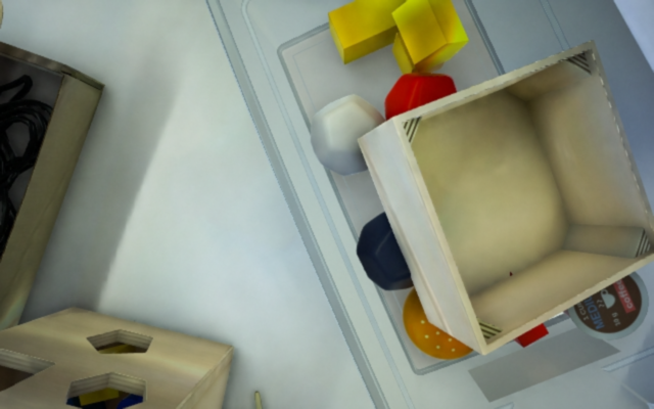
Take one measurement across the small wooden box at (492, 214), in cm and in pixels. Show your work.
Real span ≈ 14.1 cm
Edge pixels: (401, 250), (634, 160)
Span in pixels = √((634 − 401)² + (250 − 160)²) = 250 px
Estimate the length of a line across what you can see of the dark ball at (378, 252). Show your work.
Real span ≈ 5.0 cm
Edge pixels: (366, 223), (394, 290)
Span in pixels = √((394 − 366)² + (290 − 223)²) = 73 px
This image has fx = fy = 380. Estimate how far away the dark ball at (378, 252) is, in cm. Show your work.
Distance from the camera = focal length × real span ÷ span in pixels = 380 × 5.0 ÷ 73 = 26.0 cm
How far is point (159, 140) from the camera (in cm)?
31.2
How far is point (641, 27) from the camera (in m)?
0.158
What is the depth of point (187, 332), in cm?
30.7
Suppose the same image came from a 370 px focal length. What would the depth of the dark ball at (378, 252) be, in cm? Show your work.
Distance from the camera = focal length × real span ÷ span in pixels = 370 × 5.0 ÷ 73 = 25.3 cm
